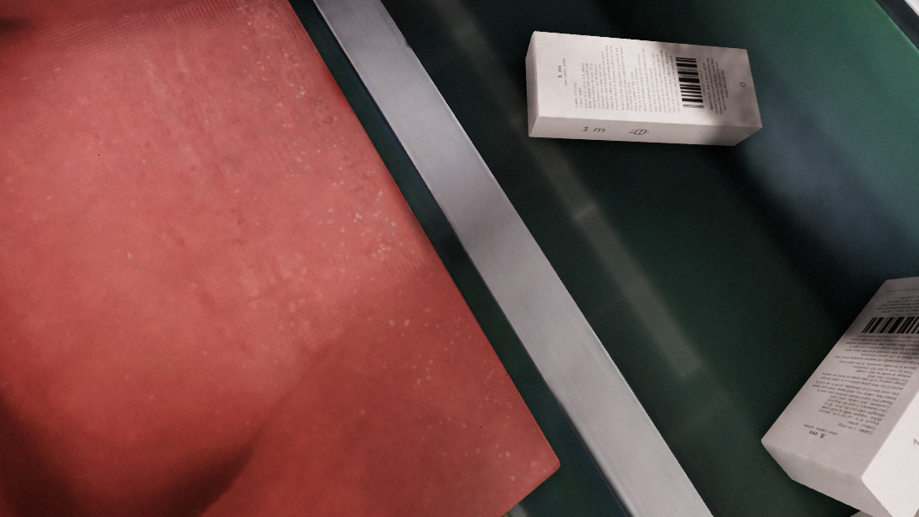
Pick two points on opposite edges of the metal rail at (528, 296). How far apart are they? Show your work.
Actual span ≈ 4.0 cm
Opposite edges: (502, 314), (559, 277)
Apparent span = sqrt((559 - 502)^2 + (314 - 277)^2) = 68 px
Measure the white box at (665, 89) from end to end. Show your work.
Actual span ≈ 16.0 cm
Opposite edges: (526, 83), (755, 94)
Apparent span = sqrt((755 - 526)^2 + (94 - 83)^2) = 229 px
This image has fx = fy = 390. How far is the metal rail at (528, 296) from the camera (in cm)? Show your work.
Distance = focal length * actual span / apparent span = 390 * 4.0 / 68 = 22.9 cm
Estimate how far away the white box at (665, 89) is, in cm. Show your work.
Distance = focal length * actual span / apparent span = 390 * 16.0 / 229 = 27.2 cm
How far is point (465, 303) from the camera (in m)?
0.222
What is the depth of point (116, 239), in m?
0.204
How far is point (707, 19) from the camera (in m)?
0.319
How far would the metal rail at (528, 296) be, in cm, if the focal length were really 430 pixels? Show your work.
Distance = focal length * actual span / apparent span = 430 * 4.0 / 68 = 25.3 cm
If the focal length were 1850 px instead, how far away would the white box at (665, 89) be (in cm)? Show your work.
Distance = focal length * actual span / apparent span = 1850 * 16.0 / 229 = 129.3 cm
